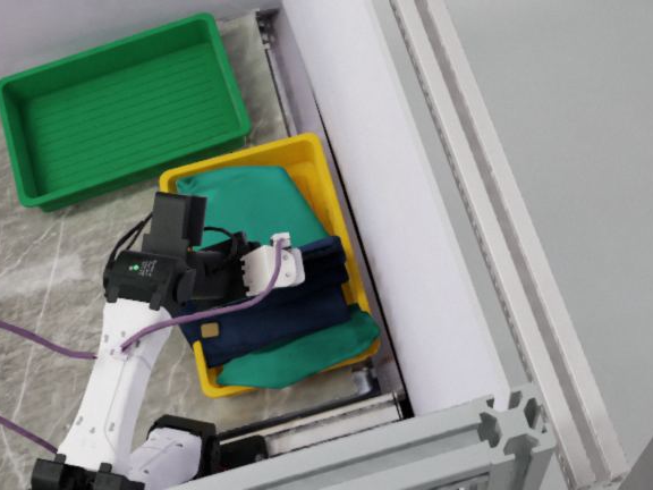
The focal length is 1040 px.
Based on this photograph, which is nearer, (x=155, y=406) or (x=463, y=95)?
(x=463, y=95)

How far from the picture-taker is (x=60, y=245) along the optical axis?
1.625 m

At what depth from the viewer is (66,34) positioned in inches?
69.65

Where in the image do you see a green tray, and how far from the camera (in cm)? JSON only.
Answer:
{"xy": [113, 92], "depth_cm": 173.7}

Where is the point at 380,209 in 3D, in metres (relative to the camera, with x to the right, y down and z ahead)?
(0.053, -0.035, 1.025)

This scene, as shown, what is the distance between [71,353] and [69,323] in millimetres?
536

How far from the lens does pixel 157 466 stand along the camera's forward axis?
1179 mm

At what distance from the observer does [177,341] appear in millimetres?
1535

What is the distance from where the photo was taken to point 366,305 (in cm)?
146.2

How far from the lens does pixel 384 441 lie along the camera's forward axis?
1.488 feet

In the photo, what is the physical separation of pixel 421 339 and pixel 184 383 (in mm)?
611

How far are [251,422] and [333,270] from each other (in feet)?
0.801

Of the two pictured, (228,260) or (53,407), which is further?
(53,407)

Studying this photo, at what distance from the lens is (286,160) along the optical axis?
1.623 meters

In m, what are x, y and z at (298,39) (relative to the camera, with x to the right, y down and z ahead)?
(-0.045, -0.336, 1.699)

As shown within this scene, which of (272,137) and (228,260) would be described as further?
(272,137)

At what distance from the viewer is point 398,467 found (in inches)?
17.64

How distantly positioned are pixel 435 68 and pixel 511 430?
284 mm
